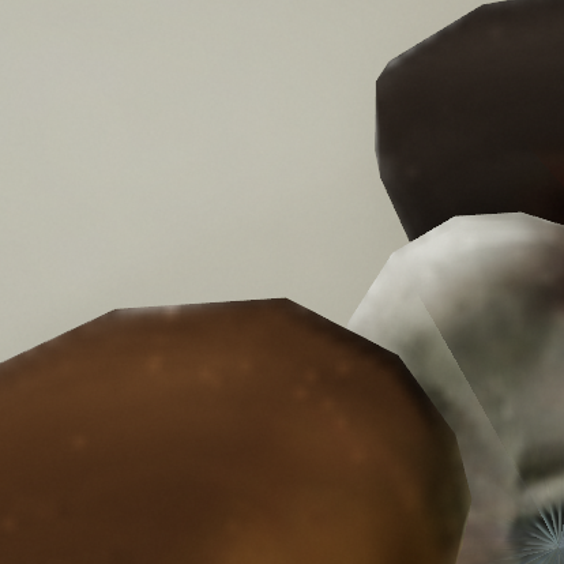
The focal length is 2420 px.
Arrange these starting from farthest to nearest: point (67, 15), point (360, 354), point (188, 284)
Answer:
1. point (67, 15)
2. point (188, 284)
3. point (360, 354)

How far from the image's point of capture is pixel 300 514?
32.1 centimetres

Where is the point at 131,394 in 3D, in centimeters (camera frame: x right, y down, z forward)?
(-2.0, 1.5, 32.6)

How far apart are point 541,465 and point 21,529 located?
8.8 centimetres

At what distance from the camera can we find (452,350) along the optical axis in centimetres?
34.8

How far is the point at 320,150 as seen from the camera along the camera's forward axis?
18.17 inches

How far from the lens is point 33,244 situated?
454 mm

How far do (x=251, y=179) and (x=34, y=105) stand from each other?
0.151ft

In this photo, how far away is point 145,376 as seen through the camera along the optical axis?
326mm

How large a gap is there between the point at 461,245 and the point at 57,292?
0.420 ft

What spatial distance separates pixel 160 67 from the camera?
18.64 inches

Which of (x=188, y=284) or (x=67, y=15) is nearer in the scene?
(x=188, y=284)

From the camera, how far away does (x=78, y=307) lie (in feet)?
1.466

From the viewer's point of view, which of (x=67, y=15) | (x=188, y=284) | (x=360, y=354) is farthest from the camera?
(x=67, y=15)

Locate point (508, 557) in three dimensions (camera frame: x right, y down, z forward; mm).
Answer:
(38, 46, 402)

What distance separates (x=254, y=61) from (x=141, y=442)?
16.3 centimetres

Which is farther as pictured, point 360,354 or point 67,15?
point 67,15

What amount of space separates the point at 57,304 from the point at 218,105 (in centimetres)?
5.2

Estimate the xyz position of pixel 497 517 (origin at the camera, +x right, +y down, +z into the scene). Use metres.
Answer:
(0.035, 0.038, 0.387)

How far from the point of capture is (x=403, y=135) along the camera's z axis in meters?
0.380

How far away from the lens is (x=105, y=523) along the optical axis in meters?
0.327
